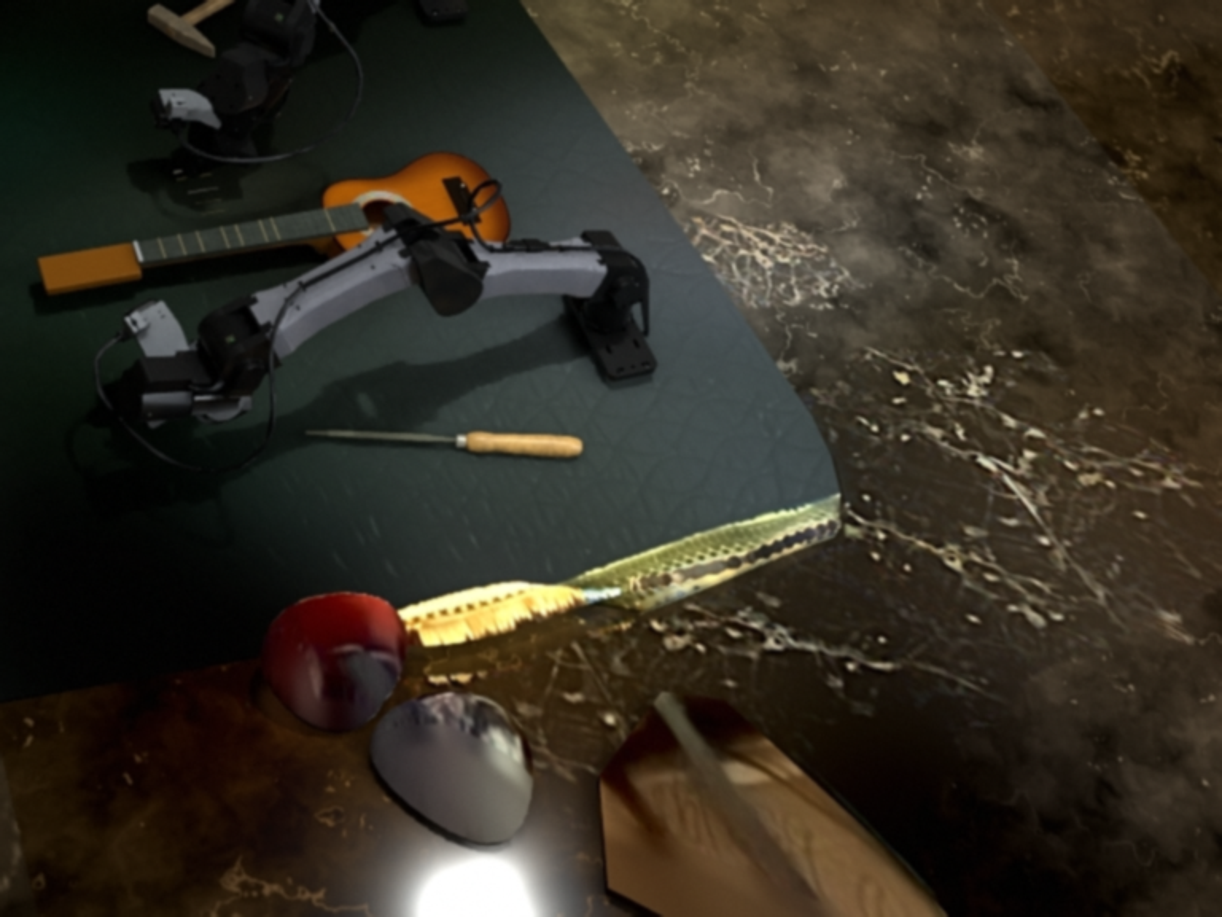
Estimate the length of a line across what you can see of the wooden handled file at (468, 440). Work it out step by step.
True size ≈ 32.7 cm
Opposite edges: (315, 431), (582, 447)
Size in the image = √((582 - 315)² + (447 - 431)²) = 267 px
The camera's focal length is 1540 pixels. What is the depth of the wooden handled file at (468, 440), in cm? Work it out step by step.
Distance = focal length × true size / size in the image = 1540 × 32.7 / 267 = 188.6 cm
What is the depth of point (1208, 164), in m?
2.523
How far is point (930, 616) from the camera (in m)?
1.898
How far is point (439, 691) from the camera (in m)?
1.718
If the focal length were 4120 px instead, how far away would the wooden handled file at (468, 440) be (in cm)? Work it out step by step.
Distance = focal length × true size / size in the image = 4120 × 32.7 / 267 = 504.6 cm
